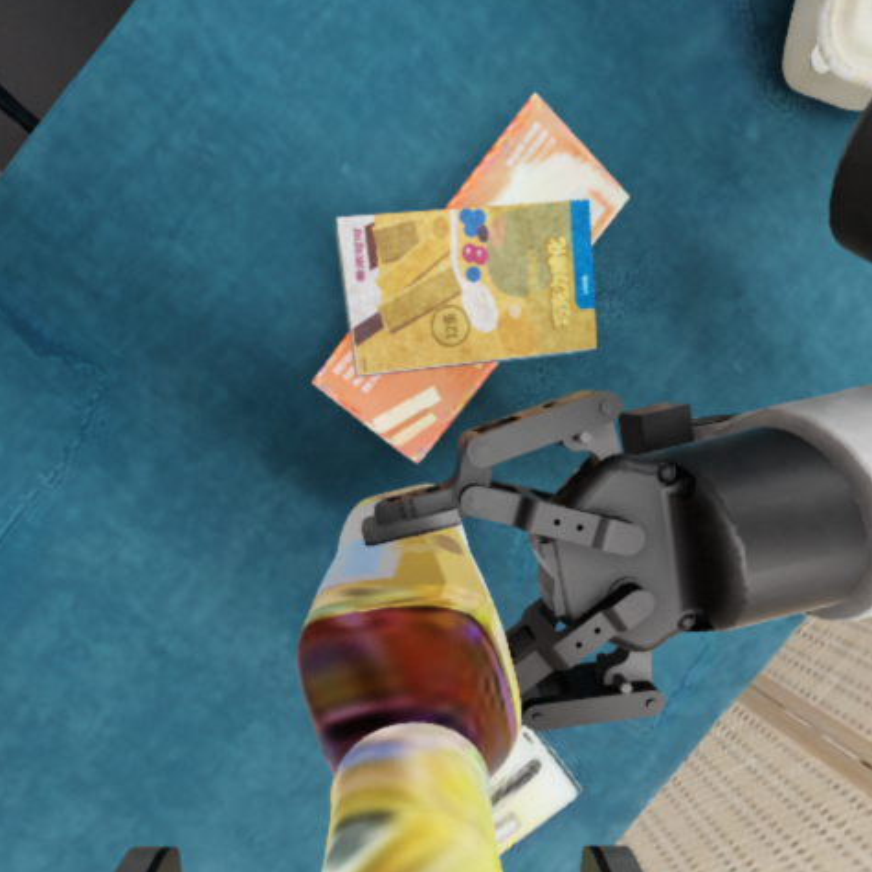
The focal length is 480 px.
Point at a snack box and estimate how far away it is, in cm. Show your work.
Position in the image: (474, 257)
Endpoints: (345, 297), (592, 275)
Size in the image = √((592 - 345)² + (297 - 275)²) = 248 px
Actual size ≈ 15.2 cm
Distance from the camera = focal length · actual size / size in the image = 480 · 15.2 / 248 = 29.4 cm
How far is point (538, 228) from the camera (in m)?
0.284
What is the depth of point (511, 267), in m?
0.285
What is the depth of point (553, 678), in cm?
21.5
